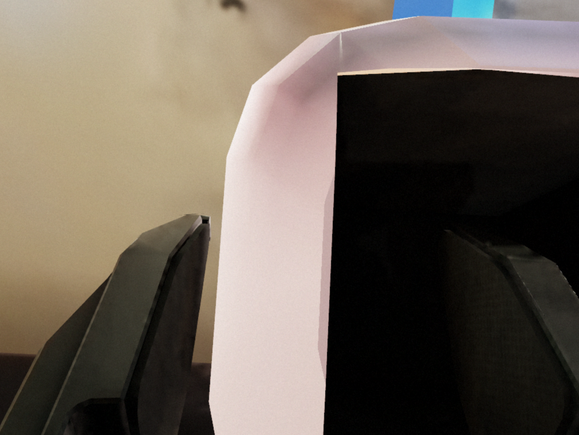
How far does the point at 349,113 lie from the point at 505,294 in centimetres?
5.0

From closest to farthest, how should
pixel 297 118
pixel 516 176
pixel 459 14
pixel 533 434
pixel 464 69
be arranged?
1. pixel 533 434
2. pixel 297 118
3. pixel 464 69
4. pixel 516 176
5. pixel 459 14

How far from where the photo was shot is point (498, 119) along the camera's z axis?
0.355ft

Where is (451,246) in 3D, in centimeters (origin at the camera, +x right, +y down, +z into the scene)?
(3.0, 0.5, 10.0)

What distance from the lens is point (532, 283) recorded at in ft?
0.241

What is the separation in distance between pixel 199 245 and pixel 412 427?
84mm

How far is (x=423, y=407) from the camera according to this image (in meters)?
0.177

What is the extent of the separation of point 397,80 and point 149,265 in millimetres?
52

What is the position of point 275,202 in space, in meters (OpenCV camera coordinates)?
(-0.002, -0.003, 0.088)

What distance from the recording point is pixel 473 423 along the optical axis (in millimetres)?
85

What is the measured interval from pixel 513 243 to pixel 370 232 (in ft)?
0.368

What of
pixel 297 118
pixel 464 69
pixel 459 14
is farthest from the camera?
pixel 459 14

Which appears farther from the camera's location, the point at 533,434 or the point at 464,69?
the point at 464,69

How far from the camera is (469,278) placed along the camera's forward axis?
0.295 ft

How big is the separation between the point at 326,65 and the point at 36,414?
6.8cm

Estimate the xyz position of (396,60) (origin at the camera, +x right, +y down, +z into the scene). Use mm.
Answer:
(18, -26, 90)

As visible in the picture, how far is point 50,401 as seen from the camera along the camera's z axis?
0.209 ft

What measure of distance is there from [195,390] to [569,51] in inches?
13.10

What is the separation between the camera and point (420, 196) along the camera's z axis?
7.04 inches

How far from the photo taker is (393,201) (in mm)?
188

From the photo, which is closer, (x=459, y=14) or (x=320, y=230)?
(x=320, y=230)

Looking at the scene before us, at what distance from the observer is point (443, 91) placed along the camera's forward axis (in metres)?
0.097

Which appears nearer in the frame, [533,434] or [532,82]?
[533,434]
